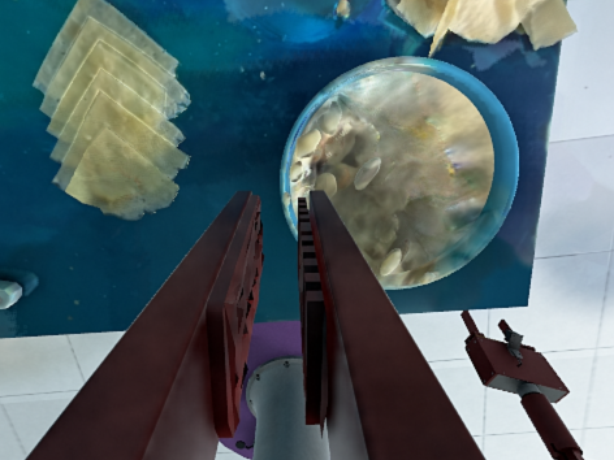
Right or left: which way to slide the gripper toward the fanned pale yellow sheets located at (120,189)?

Should be left.

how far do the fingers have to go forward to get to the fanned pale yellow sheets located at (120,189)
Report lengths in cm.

Looks like 12.9 cm.

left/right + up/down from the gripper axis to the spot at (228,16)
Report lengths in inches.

It's 1.4 in left and 3.3 in up.

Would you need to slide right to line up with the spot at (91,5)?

No

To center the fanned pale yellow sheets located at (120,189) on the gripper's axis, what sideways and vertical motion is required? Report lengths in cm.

It's 11.6 cm left and 2.6 cm down.

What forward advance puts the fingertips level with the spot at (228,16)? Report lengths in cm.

Estimated 13.1 cm.

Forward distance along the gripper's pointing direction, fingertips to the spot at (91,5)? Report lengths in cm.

13.3 cm along the approach axis.

